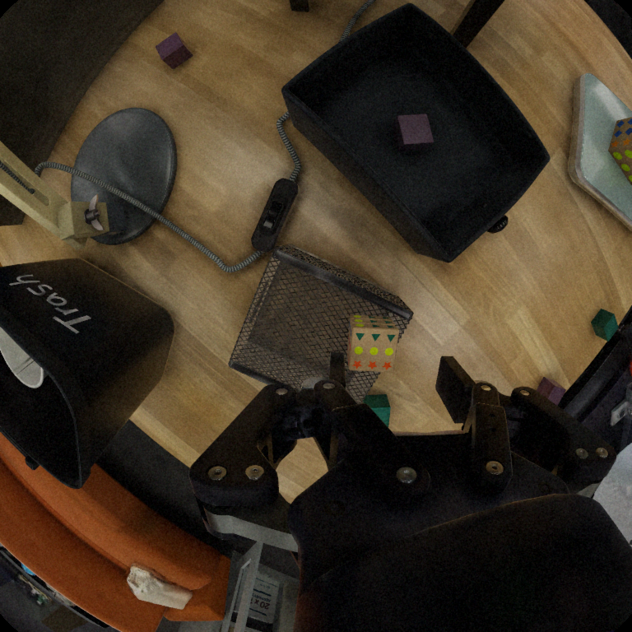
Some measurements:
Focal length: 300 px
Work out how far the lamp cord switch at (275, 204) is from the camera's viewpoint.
9 inches
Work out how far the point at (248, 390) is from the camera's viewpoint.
12 inches
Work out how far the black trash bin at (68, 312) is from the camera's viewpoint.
7 inches
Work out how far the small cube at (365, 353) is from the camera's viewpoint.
7 inches
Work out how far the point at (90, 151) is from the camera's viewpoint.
9 inches
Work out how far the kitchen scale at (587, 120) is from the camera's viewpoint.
7 inches
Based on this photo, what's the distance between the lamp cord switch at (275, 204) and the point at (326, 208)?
2 inches
